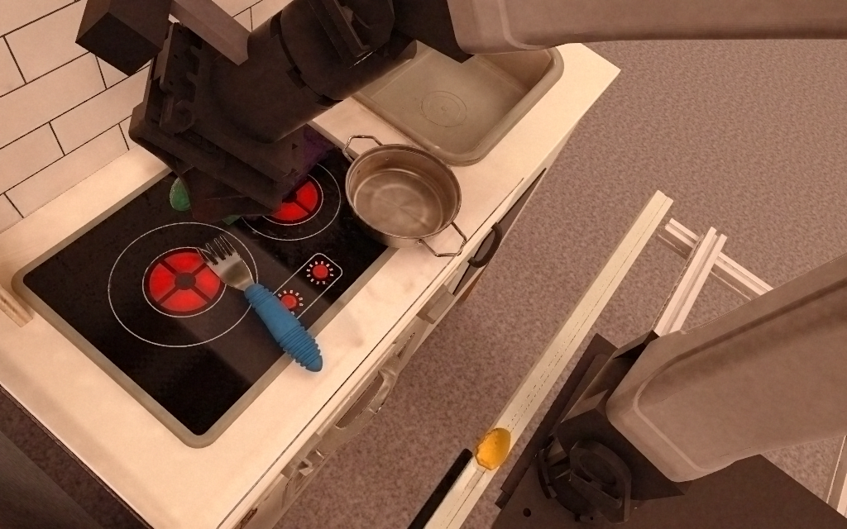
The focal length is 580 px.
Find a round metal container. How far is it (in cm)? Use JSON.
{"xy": [413, 215], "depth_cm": 52.0}
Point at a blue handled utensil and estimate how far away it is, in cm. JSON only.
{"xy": [296, 334], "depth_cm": 43.2}
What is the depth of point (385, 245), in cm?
50.1
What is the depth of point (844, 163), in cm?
172.9
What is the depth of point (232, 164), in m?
0.349
